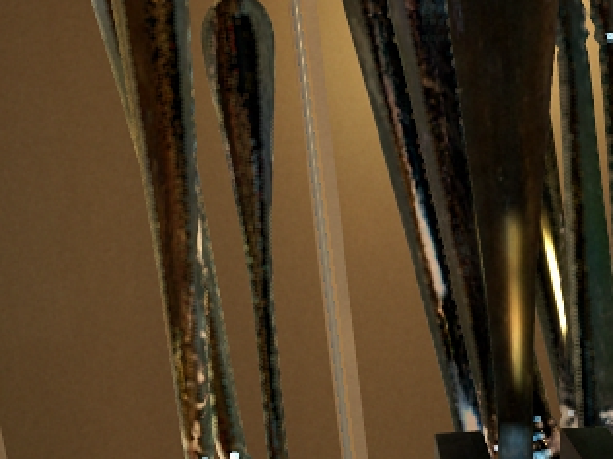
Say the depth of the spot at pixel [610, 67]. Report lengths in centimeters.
17.3 cm
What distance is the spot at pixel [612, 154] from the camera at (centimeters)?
17.6 cm
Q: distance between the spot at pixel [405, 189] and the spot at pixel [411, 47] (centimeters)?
2.3 cm
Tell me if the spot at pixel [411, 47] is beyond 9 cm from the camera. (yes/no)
yes
